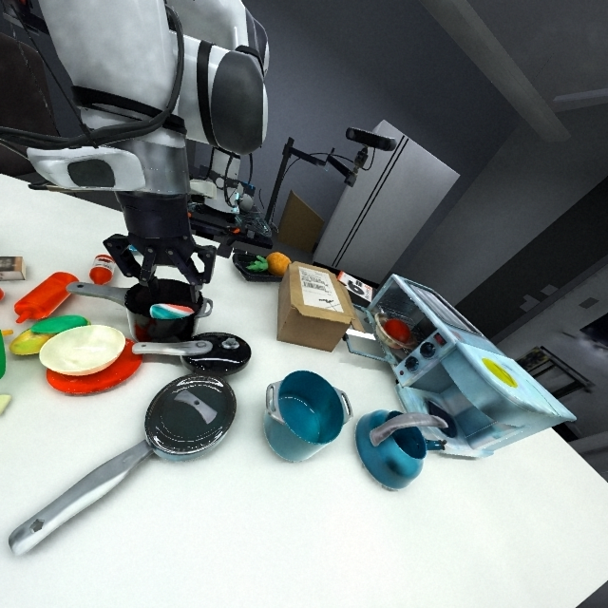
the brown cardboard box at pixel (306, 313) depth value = 42 centimeters
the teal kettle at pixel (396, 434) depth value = 41 centimeters
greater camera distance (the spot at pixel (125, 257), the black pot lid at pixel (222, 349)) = The black pot lid at pixel (222, 349)
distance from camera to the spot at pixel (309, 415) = 37 centimeters
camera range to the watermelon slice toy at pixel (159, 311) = 31 centimeters
